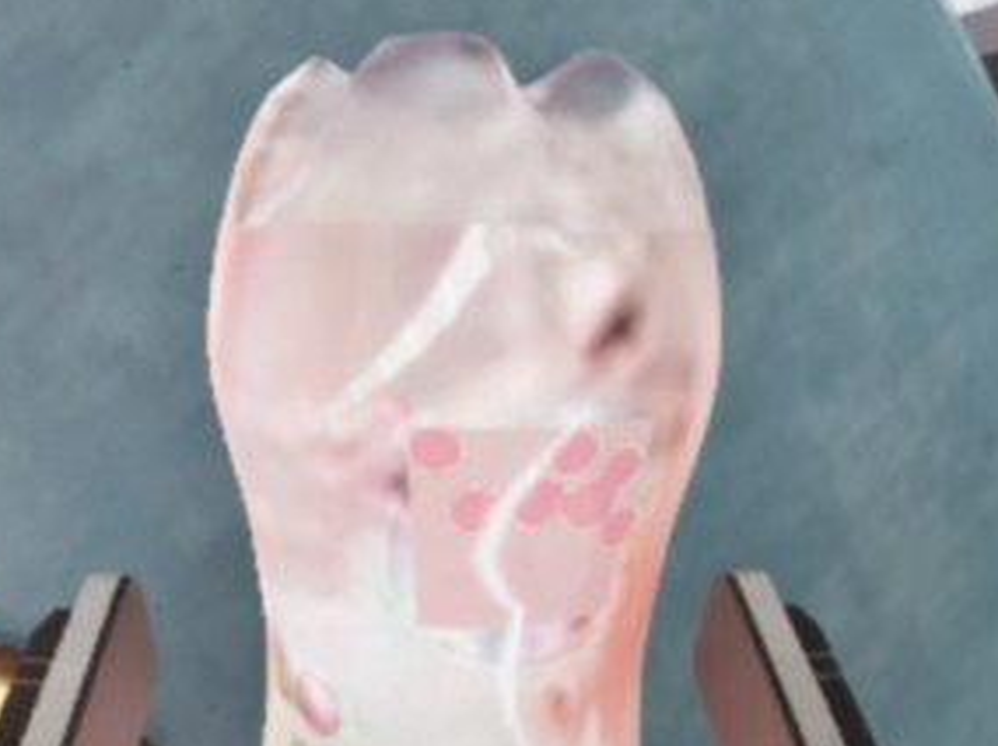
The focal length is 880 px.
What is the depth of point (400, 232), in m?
0.086
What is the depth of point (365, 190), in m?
0.088
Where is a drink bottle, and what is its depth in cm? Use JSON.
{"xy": [495, 443], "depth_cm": 8.8}
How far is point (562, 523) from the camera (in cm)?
9.3
